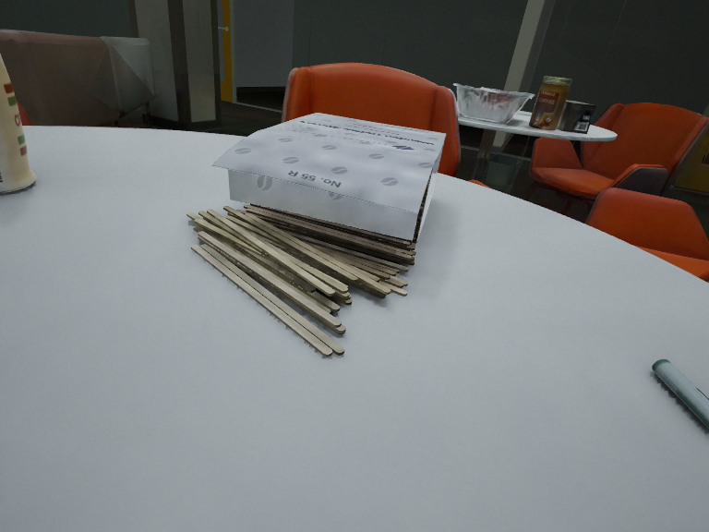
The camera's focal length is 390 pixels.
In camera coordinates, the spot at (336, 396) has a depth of 0.172 metres.
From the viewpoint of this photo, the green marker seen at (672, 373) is 0.201 metres away.
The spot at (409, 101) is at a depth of 1.226 metres.
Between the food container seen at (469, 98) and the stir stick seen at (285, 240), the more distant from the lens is the food container.
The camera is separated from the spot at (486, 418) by 0.171 metres.
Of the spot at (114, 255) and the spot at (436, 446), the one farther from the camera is the spot at (114, 255).
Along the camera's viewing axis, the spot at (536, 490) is 0.144 metres out.
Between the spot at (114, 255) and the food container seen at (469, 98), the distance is 1.337 metres.
